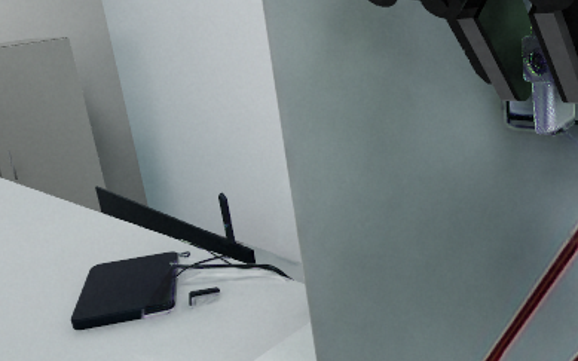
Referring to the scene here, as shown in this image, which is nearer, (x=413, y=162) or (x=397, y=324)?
(x=413, y=162)

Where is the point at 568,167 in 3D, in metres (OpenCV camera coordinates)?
(0.098, -0.004, 0.193)

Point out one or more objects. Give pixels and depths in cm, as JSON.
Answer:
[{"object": "black box", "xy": [112, 303], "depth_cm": 81.9}]

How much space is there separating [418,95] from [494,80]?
7.0cm

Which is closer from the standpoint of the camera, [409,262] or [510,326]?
[510,326]

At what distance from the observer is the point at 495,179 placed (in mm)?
218

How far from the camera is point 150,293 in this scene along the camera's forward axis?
82.8 centimetres

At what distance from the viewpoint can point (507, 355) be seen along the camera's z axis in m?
0.242

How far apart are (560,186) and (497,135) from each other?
3.0 centimetres

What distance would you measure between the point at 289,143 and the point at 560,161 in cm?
15.0

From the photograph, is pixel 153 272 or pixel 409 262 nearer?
pixel 409 262

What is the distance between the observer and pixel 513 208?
0.216m

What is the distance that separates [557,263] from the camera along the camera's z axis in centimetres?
20.9

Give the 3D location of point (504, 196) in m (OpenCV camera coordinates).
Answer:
(0.084, 0.007, 0.217)

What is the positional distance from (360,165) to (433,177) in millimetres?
42

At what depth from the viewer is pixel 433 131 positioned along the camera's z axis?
9.19 inches

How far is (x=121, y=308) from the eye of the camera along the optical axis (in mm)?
803

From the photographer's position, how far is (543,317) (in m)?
0.222
